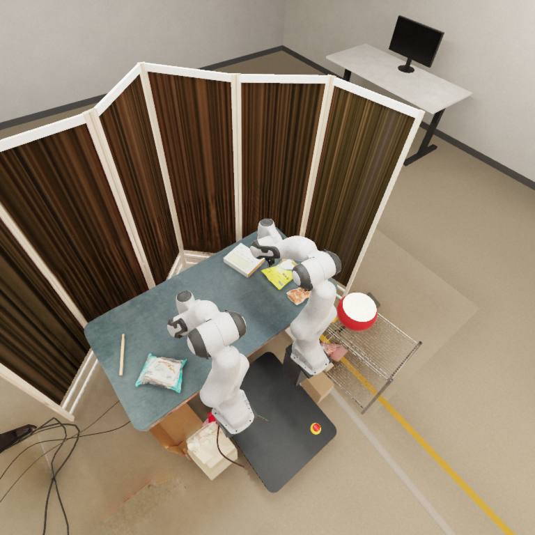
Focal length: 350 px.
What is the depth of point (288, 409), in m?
2.305
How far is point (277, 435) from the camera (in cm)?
220.8
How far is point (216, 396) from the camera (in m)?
1.393
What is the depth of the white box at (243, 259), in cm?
242.7
